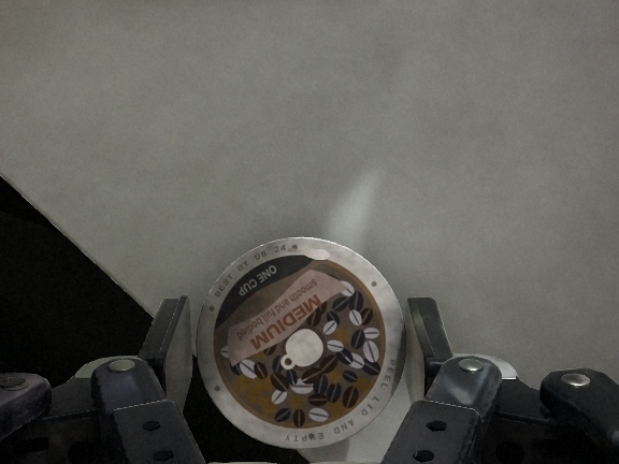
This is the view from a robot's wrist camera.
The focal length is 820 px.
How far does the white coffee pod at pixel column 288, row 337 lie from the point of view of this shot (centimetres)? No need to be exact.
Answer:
Approximately 20 centimetres.
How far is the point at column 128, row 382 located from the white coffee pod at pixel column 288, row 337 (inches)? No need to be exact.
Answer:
Approximately 2 inches.
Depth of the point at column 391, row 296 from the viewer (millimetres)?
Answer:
Approximately 199 millimetres.
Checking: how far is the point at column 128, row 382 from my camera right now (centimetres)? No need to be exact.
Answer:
Approximately 15 centimetres.
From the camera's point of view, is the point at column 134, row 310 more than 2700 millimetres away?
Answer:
No.
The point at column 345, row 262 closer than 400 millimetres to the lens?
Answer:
Yes.
